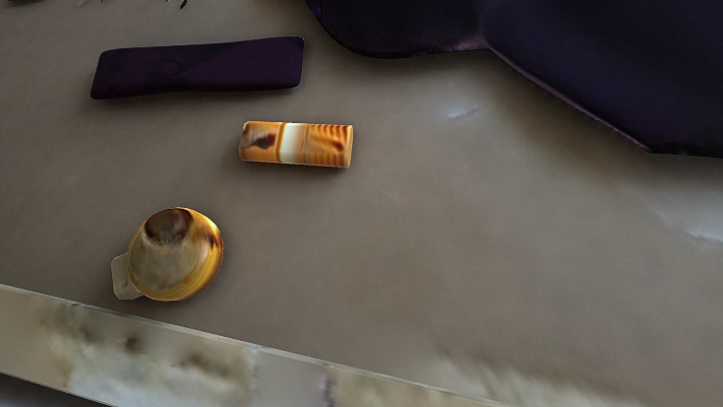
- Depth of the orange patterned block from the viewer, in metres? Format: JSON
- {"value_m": 0.307}
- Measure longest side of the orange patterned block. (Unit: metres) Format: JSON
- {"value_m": 0.100}
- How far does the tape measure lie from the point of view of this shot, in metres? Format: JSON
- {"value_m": 0.277}
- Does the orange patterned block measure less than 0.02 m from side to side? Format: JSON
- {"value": false}
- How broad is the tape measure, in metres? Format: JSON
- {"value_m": 0.076}
